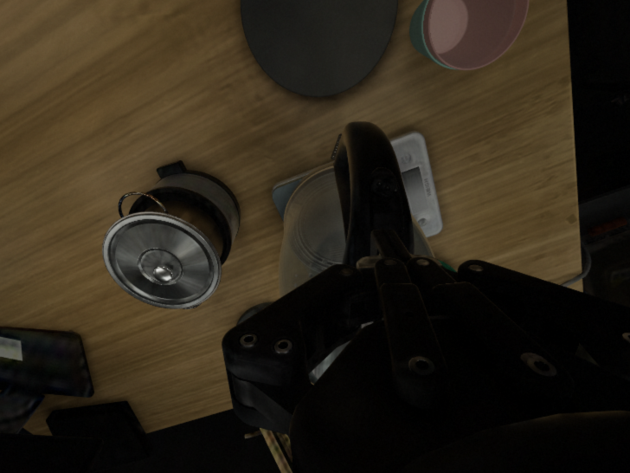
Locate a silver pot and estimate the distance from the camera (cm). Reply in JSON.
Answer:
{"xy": [208, 226], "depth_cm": 35.2}

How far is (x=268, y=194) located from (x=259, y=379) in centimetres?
36.4

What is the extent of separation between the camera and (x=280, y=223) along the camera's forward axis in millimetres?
453

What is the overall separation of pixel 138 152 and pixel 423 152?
0.36 meters

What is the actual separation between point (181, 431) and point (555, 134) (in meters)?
1.49

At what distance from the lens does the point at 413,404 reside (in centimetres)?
6.8

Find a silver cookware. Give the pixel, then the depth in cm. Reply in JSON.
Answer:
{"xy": [181, 260], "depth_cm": 32.6}

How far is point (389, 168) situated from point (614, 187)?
1502 millimetres

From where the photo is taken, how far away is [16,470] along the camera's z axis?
436 millimetres

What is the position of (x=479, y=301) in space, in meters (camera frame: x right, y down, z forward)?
(0.048, 0.019, 0.094)

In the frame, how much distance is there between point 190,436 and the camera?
4.201ft

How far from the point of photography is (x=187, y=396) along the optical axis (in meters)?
0.65

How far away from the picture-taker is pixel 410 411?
68 millimetres

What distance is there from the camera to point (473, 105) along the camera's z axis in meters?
0.38

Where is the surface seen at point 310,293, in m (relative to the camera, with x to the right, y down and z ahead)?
(-0.002, 0.019, 0.108)

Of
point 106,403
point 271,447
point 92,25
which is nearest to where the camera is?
point 92,25

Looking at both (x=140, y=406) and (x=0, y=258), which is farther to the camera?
(x=140, y=406)

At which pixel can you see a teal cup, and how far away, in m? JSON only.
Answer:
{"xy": [415, 19], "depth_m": 0.300}

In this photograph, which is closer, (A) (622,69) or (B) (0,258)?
(B) (0,258)

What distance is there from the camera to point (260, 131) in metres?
0.39
